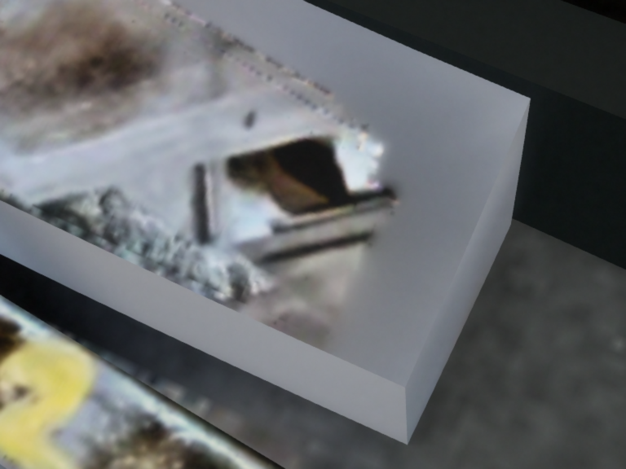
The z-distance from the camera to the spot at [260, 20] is fourteen inches.
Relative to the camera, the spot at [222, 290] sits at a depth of thirteen inches.
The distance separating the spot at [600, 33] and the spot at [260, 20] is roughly five inches.
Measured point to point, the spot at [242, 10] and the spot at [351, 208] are three inches apart.
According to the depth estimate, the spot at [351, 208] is thirteen inches from the camera.
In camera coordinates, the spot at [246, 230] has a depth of thirteen inches.
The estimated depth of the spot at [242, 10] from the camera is fourteen inches.
